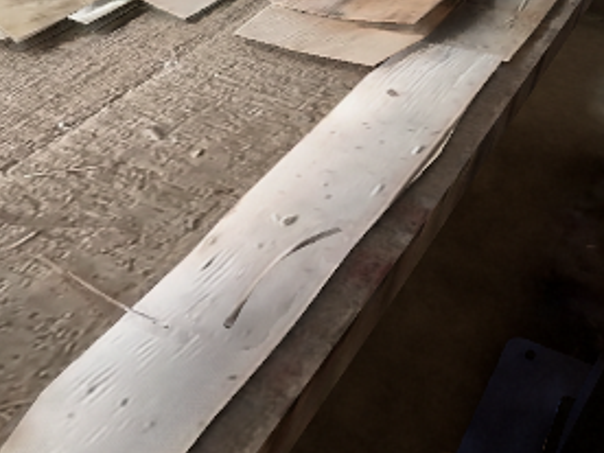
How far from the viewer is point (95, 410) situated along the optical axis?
31.7 centimetres

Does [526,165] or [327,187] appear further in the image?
[526,165]

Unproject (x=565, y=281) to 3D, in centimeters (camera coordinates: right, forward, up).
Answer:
(51.7, 169.8, -11.2)

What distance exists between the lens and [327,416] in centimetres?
133.8

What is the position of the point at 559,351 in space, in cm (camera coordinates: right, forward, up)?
(45.9, 153.7, -23.0)

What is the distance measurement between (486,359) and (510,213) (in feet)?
1.558

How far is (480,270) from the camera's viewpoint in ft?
5.566

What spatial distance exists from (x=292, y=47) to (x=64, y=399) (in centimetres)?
38.9

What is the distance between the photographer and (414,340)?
1.514 m

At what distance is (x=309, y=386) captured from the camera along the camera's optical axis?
1.187ft

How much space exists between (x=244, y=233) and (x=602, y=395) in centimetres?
85.3

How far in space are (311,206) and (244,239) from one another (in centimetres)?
4.9

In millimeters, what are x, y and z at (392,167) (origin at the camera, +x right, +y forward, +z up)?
(53, 495, 35)

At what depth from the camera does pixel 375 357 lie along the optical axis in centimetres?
146.5

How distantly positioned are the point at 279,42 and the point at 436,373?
948mm

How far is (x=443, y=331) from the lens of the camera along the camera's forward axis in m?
1.541

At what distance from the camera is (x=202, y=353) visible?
35.1cm

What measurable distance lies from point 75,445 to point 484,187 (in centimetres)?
172.2

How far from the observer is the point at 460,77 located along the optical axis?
1.988ft
